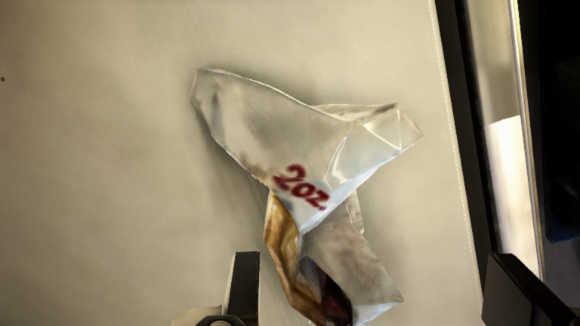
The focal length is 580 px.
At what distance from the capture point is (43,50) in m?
0.175

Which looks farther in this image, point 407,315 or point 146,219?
point 407,315

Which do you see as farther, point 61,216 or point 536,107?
point 536,107

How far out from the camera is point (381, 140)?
14.8 centimetres

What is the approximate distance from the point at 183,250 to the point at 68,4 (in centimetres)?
9.1

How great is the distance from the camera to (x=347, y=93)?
186 mm

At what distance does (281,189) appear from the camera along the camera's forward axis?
155 mm

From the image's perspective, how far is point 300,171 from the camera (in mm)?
154

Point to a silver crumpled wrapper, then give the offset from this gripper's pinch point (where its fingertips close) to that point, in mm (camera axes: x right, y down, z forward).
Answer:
(338,149), offset (-10, -37, -20)

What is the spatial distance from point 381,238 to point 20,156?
4.97 inches

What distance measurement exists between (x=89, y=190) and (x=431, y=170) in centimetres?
11.7

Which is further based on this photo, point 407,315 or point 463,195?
point 407,315

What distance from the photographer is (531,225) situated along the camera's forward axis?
271mm

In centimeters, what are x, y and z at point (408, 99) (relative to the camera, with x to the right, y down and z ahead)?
(3.9, -2.1, 18.8)

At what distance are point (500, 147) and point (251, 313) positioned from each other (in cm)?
16.9

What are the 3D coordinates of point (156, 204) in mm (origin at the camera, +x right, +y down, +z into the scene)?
(-46, 14, 198)

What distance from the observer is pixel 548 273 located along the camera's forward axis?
4.223 feet

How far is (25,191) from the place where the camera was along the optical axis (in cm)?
19.3
